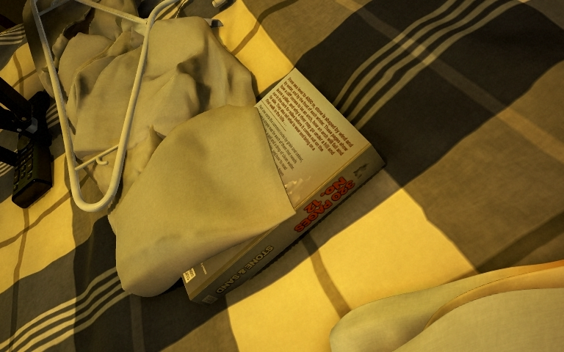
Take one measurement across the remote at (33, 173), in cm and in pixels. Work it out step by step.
Actual size ≈ 8.4 cm
Edge pixels: (30, 204), (37, 142)
Apparent size = sqrt((37 - 30)^2 + (204 - 142)^2) = 62 px
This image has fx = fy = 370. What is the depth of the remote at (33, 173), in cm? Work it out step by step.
Depth = focal length * actual size / apparent size = 370 * 8.4 / 62 = 50.1 cm
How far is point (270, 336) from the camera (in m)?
0.242
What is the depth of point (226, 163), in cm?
29.6
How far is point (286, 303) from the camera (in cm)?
25.3
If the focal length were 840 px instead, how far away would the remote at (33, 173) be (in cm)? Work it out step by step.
Depth = focal length * actual size / apparent size = 840 * 8.4 / 62 = 113.8 cm
